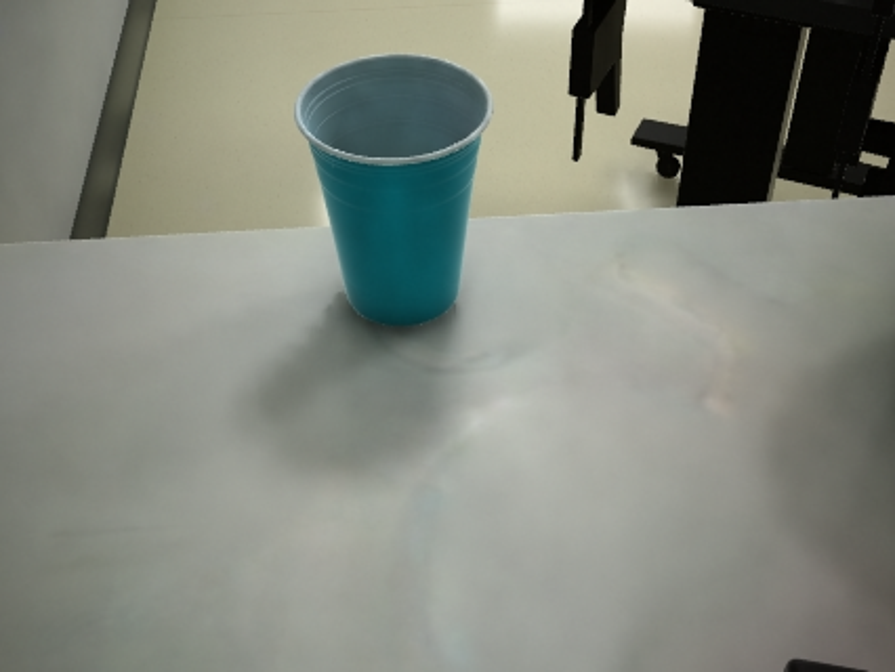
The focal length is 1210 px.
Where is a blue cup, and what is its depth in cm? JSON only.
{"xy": [400, 164], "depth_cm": 55.3}
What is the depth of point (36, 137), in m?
1.741
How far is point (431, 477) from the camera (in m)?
0.566
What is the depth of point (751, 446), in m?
0.578
